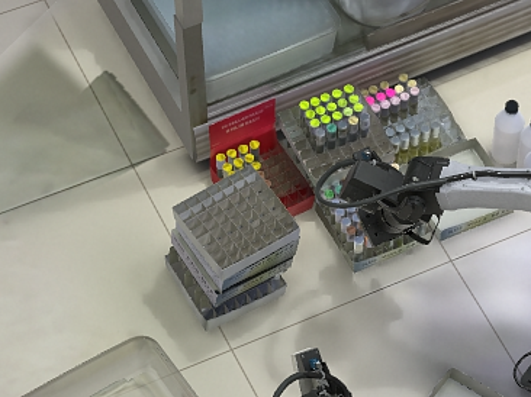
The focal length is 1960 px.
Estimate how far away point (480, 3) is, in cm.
340.2
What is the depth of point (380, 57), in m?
3.34
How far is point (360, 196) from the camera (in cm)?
294.4
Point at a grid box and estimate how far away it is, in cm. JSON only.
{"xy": [254, 220], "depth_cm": 306.6}
